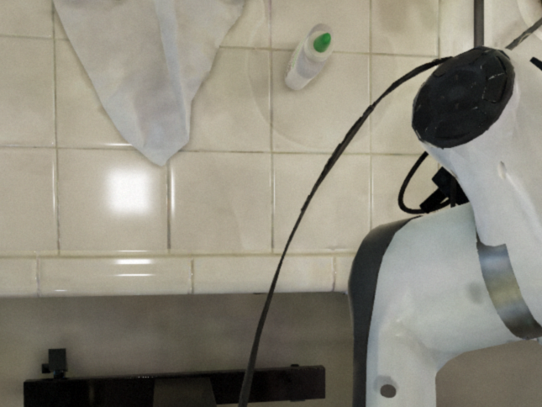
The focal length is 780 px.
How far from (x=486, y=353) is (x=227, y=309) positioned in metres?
0.642

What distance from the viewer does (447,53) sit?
35.14 inches

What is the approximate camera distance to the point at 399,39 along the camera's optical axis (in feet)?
2.886

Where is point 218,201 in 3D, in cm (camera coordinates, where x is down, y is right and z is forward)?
(-0.2, -5.6, 85.3)

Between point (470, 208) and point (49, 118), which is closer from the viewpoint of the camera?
point (470, 208)

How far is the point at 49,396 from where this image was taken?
5.280 feet

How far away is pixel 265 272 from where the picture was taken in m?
0.856

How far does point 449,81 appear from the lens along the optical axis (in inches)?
18.31

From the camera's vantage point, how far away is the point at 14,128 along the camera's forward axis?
0.828 meters

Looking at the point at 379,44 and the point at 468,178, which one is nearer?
the point at 468,178

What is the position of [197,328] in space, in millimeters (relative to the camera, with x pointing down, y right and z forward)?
(281, -165, 1758)

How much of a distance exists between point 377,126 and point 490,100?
43.9 cm

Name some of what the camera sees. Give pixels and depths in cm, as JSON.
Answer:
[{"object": "crumpled white sheet", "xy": [151, 74], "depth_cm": 84.1}, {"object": "white glue bottle", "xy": [297, 76], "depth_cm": 78.7}]

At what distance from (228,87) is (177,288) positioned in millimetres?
223

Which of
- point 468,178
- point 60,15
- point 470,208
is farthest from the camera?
point 60,15

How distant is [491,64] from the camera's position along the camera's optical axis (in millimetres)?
449

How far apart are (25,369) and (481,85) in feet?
4.866

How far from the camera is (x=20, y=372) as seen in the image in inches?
67.36
